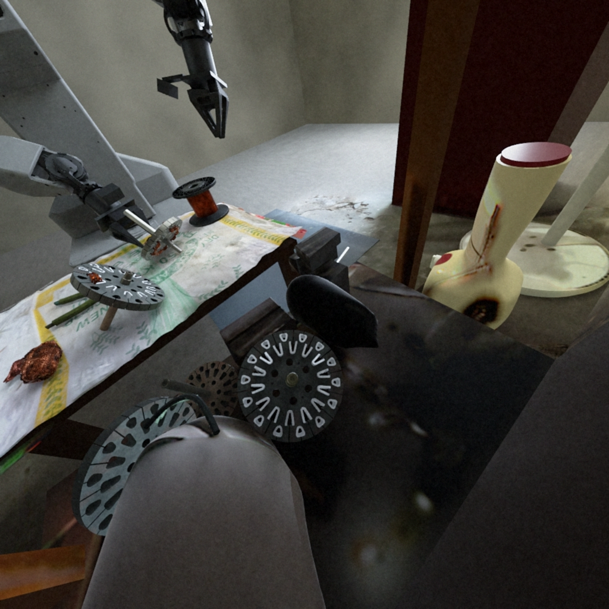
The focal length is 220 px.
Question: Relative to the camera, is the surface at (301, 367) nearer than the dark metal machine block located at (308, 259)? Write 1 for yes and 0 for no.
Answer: 1

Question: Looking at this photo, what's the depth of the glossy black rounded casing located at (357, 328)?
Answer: About 30.6 centimetres from the camera.

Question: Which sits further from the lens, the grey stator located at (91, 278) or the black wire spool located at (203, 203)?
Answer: The black wire spool is further.

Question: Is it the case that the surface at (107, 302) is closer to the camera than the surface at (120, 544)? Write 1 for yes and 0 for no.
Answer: 0

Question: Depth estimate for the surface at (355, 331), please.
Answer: 30.5 centimetres, roughly.

